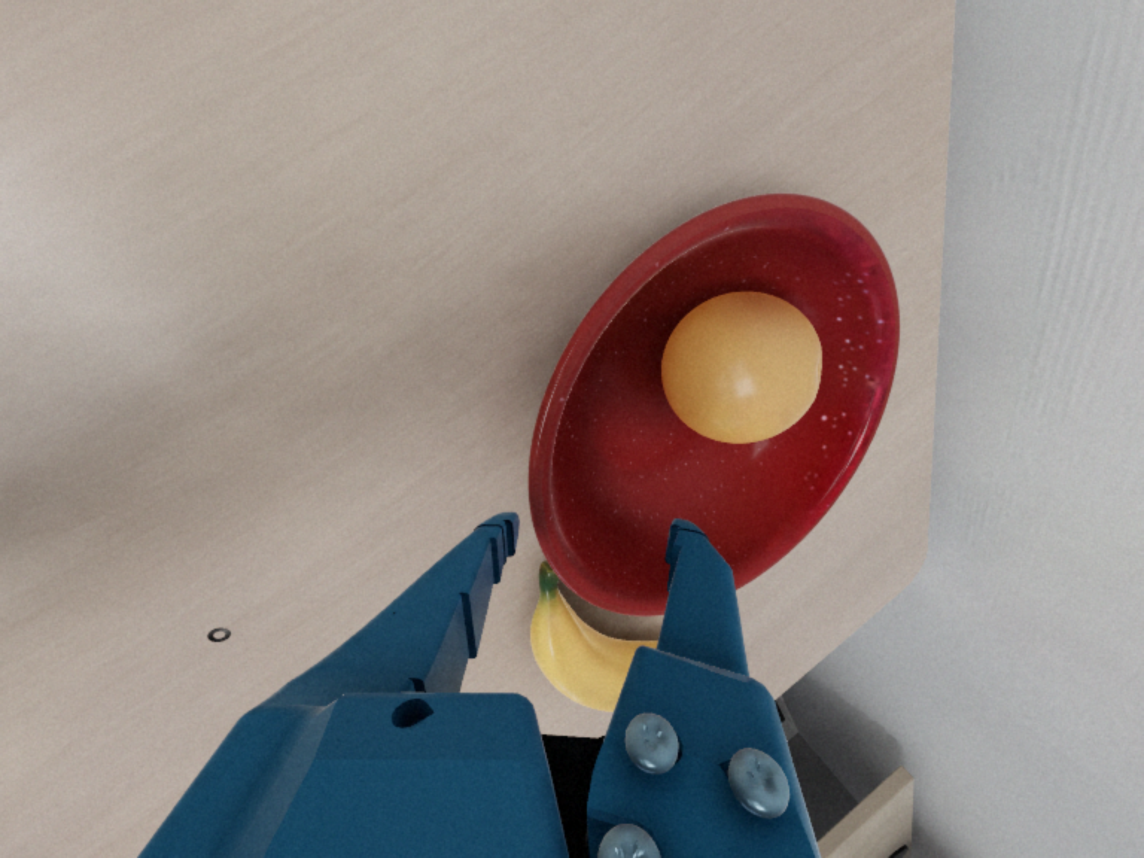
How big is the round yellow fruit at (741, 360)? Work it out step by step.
True size ~ 5.6 cm
Edges: (741, 291), (741, 443)
Apparent size = 443 - 291 = 152 px
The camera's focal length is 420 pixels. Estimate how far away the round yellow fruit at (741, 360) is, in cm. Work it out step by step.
Depth = focal length * true size / apparent size = 420 * 5.6 / 152 = 15.5 cm
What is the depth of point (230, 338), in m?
0.127
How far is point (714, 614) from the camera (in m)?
0.079
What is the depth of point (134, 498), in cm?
13.4
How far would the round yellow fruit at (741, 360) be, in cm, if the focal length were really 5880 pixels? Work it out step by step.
Depth = focal length * true size / apparent size = 5880 * 5.6 / 152 = 216.6 cm
